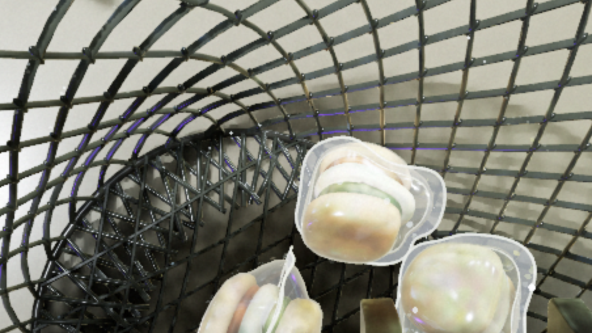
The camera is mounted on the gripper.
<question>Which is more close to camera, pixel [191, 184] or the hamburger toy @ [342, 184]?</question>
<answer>The hamburger toy @ [342, 184]</answer>
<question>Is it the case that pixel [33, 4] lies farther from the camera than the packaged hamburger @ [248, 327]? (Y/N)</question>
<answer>Y</answer>
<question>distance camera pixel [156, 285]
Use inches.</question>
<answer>~7.3 inches</answer>
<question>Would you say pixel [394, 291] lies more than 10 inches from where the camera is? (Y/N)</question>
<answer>N</answer>
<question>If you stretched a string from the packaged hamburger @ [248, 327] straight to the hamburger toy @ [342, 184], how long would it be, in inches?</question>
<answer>~1.6 inches</answer>
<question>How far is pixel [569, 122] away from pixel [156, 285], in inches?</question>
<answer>~5.3 inches</answer>
